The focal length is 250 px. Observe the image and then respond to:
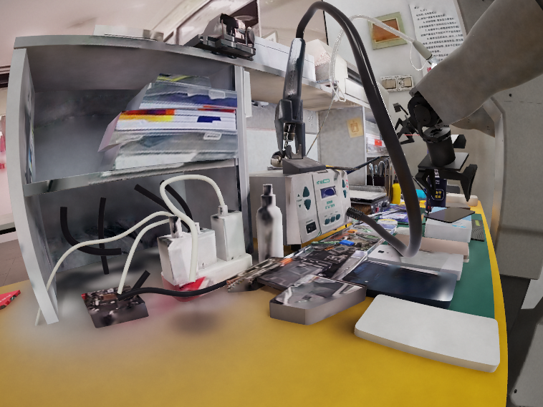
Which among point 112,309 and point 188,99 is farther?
point 188,99

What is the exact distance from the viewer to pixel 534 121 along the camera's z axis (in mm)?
321

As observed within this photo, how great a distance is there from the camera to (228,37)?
360 mm

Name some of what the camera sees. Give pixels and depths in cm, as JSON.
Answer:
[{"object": "white phone", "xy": [425, 340], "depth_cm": 17.8}, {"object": "hot air hose", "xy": [412, 217], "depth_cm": 23.4}, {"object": "grey angular block", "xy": [298, 307], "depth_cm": 24.3}]

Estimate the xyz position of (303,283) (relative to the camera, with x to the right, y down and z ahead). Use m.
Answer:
(0.038, 0.096, 0.291)

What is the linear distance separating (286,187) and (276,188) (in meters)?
0.02

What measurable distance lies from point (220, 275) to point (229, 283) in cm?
2.2

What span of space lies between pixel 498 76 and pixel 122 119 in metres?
0.47

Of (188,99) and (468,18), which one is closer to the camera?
(188,99)

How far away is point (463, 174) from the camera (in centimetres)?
39.1

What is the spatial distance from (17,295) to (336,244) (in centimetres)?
57.4

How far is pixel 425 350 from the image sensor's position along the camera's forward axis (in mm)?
166

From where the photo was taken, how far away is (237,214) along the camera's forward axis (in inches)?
14.21

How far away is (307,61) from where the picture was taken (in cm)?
55.4

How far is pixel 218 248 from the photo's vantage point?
0.36 meters

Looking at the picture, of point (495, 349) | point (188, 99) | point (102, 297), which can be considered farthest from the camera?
point (188, 99)

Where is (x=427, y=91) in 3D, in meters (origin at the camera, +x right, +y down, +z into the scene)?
(0.256, -0.184, 0.335)

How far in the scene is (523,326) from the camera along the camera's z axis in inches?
16.81
